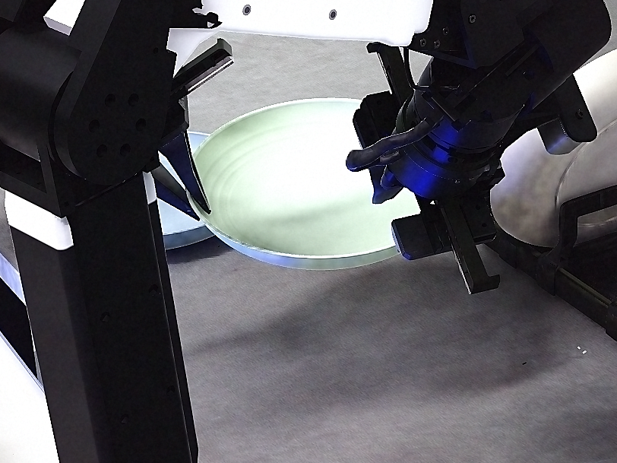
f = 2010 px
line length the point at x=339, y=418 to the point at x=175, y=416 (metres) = 0.37
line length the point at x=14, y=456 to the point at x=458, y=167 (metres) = 0.39
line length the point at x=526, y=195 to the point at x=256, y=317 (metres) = 0.22
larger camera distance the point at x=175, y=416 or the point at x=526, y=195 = point at x=526, y=195
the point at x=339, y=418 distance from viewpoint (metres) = 1.37
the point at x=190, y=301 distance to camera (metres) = 1.52
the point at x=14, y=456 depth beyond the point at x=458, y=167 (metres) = 0.19
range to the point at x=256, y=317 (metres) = 1.50
